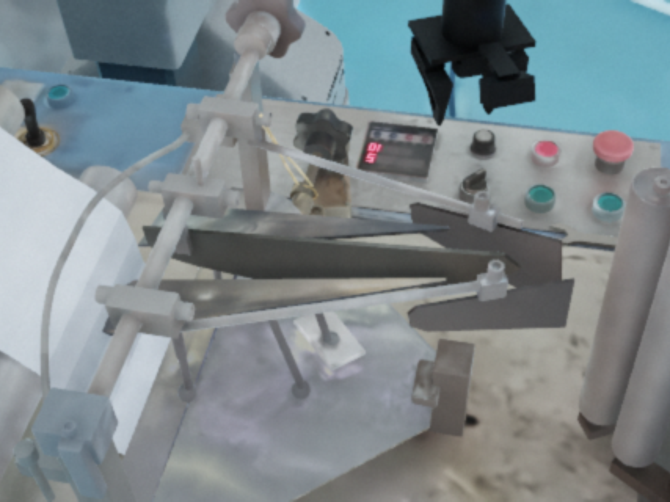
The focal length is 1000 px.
depth check: the red stop button at column 609, row 146 vs the spot at column 236, row 102, which is farther
=> The red stop button at column 609, row 146.
How far is the spot at column 93, row 338 from me, looking through this camera? No need to be exact.
=> 32 inches.
The spot at column 331, row 163 vs the spot at column 609, row 135, which is nearer the lens?
=> The spot at column 331, row 163.
Say whether the curved grey cable at column 154, row 157 is located less than 20 inches from the camera that shot this. True or false?
=> False.
Could you estimate how far the spot at column 193, row 116 is from the camera? No need to be exact.
=> 28 inches.
Give me the range from the camera to the spot at column 8, row 212. No need to be exact.
=> 31 inches.
If I'm looking through this camera, how far away is the spot at column 168, row 43? No need to be exact.
=> 56 inches.
